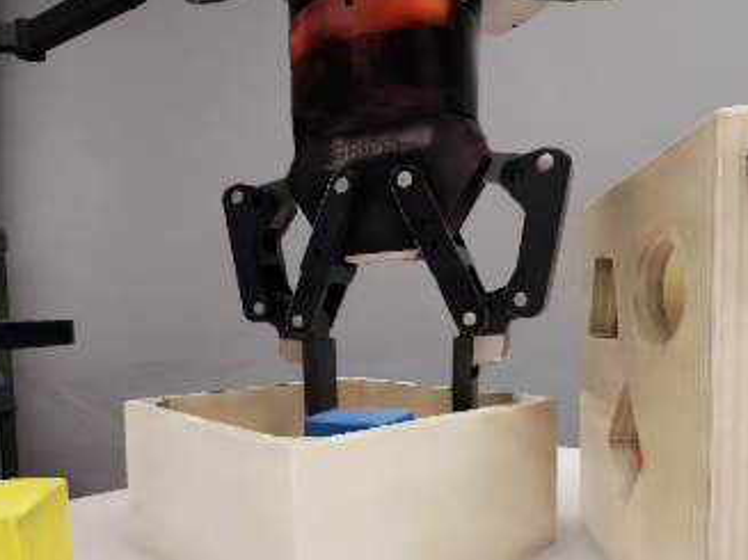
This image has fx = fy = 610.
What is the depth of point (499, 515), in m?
0.226
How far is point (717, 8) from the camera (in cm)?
122.9
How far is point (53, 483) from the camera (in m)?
0.153
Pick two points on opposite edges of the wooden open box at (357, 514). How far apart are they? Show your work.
True size ≈ 17.6 cm
Endpoints: (132, 538), (557, 494)
Size in pixels = sqrt((557 - 132)^2 + (538 - 494)^2) = 427 px
